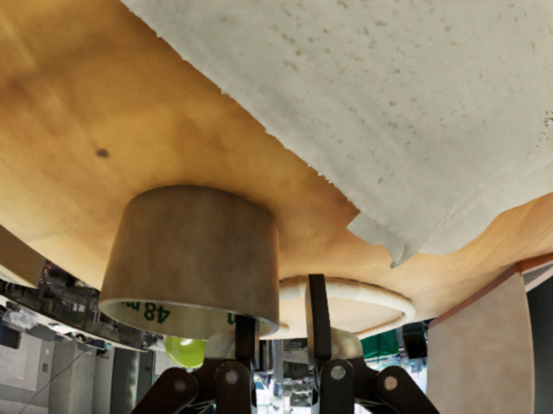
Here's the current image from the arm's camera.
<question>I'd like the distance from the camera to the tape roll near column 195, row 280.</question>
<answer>Approx. 8.5 centimetres.</answer>
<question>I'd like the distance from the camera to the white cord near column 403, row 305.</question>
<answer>Approx. 24.5 centimetres.</answer>
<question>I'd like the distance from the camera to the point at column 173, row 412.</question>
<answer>Approx. 6.8 centimetres.</answer>
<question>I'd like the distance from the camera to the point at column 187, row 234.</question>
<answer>Approx. 9.3 centimetres.</answer>
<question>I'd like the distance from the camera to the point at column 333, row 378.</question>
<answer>Approx. 7.7 centimetres.</answer>
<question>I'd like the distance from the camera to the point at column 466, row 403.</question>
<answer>Approx. 23.4 centimetres.</answer>
